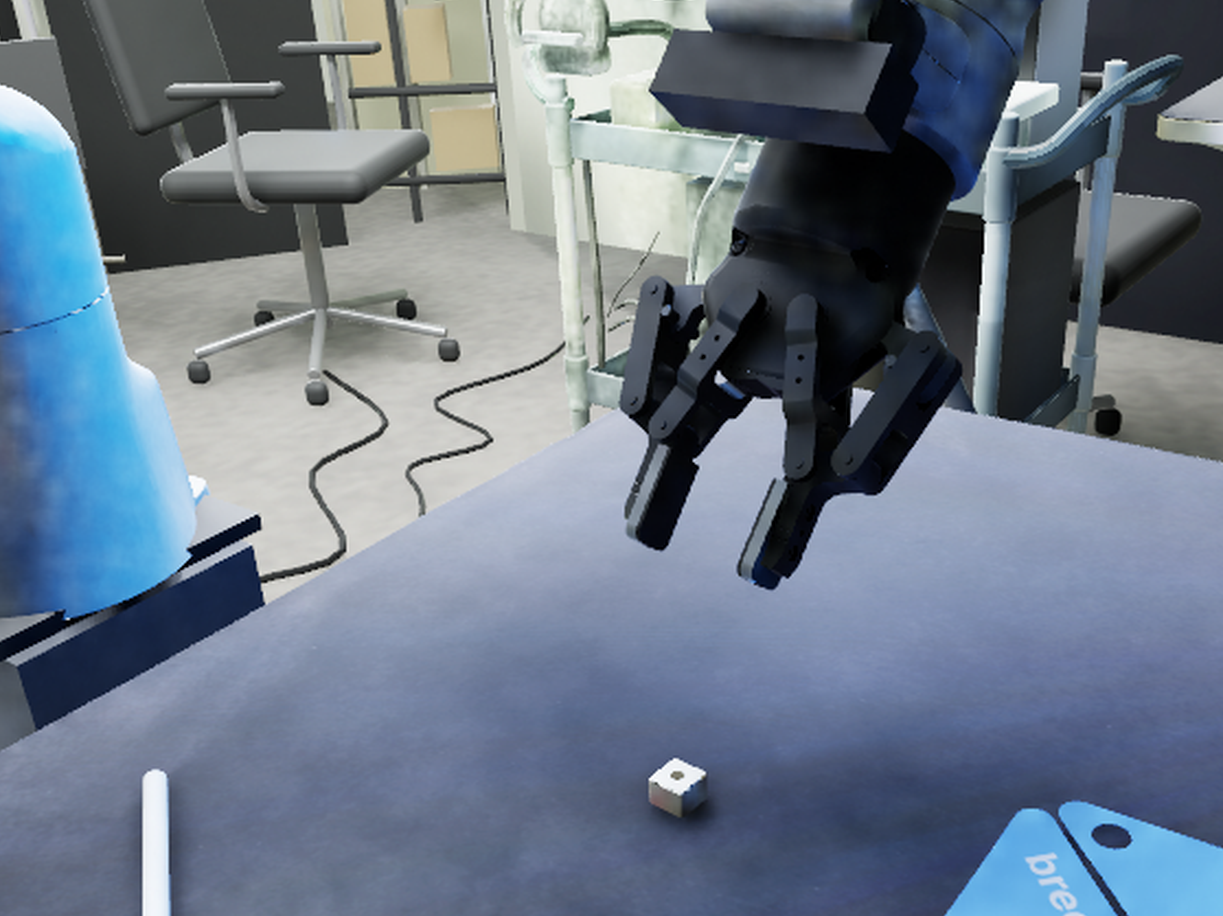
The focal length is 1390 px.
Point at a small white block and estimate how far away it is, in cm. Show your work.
Location: (680, 789)
Edges: (653, 775), (703, 800)
Span in pixels = sqrt((703 - 653)**2 + (800 - 775)**2) = 56 px
Actual span ~ 2.2 cm
Distance from the camera = focal length * actual span / span in pixels = 1390 * 2.2 / 56 = 54.6 cm
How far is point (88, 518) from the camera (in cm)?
67.4
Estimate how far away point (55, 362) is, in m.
0.646
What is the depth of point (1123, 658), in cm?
61.1
